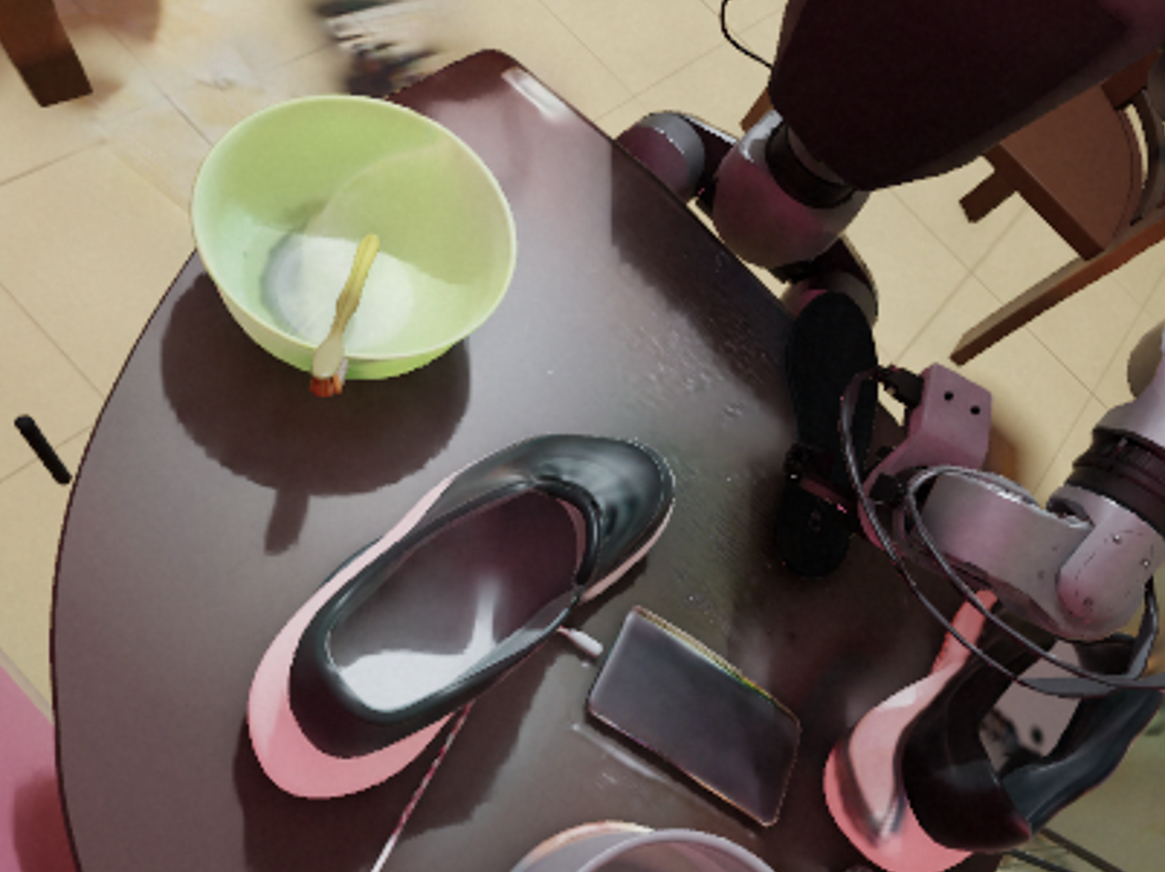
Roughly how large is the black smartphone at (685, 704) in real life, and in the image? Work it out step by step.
Physical size ≈ 14.3 cm
Edge pixels: (608, 654), (790, 772)
Size in pixels = √((790 - 608)² + (772 - 654)²) = 217 px
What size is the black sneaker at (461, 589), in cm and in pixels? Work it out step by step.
Physical size ≈ 27.3 cm
Edge pixels: (261, 767), (631, 440)
Size in pixels = √((631 - 261)² + (767 - 440)²) = 494 px
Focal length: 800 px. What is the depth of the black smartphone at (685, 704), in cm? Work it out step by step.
Depth = focal length · physical size / size in pixels = 800 · 14.3 / 217 = 52.7 cm
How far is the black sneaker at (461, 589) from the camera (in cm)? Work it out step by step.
Depth = focal length · physical size / size in pixels = 800 · 27.3 / 494 = 44.2 cm
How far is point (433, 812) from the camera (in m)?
0.454
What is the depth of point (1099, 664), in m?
0.534
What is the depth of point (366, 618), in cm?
43.7
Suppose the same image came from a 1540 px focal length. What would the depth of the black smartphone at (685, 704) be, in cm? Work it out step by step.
Depth = focal length · physical size / size in pixels = 1540 · 14.3 / 217 = 101.5 cm
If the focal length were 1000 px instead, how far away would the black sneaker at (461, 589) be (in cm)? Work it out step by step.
Depth = focal length · physical size / size in pixels = 1000 · 27.3 / 494 = 55.3 cm
